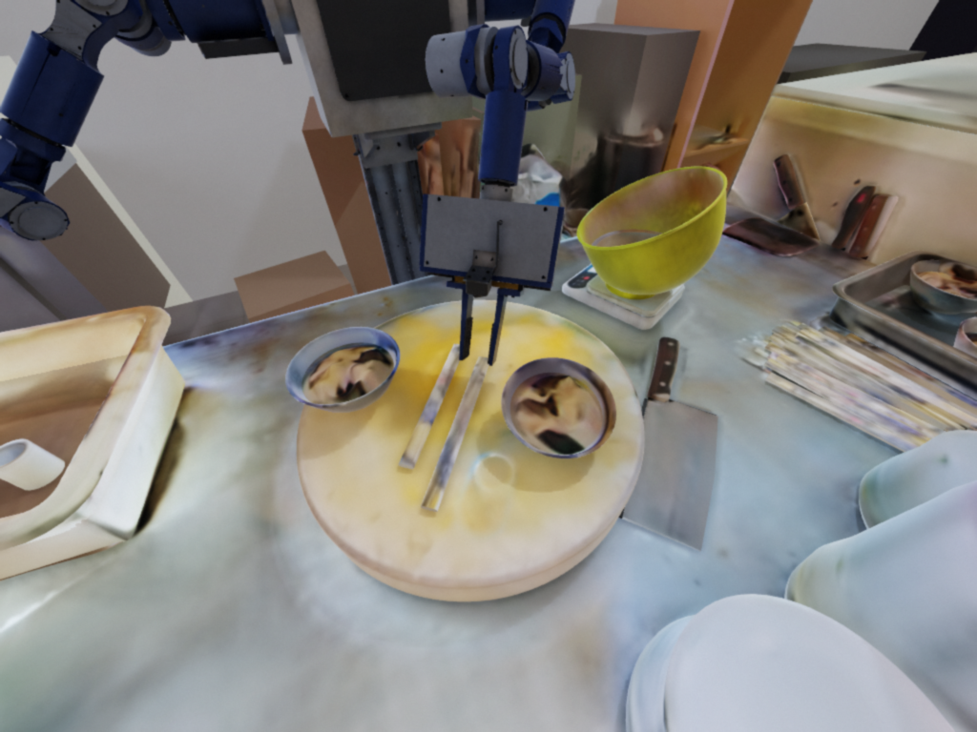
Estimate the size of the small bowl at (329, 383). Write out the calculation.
True size ≈ 13.2 cm
Opposite edges: (287, 369), (396, 369)
Apparent size = 396 − 287 = 109 px
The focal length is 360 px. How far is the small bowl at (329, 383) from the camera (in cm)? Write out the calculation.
Distance from the camera = focal length × true size / apparent size = 360 × 13.2 / 109 = 43.6 cm
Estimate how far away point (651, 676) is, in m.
0.28
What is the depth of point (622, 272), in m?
0.54
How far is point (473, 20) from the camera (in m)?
0.67
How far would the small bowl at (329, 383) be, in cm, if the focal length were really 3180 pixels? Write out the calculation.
Distance from the camera = focal length × true size / apparent size = 3180 × 13.2 / 109 = 385.1 cm
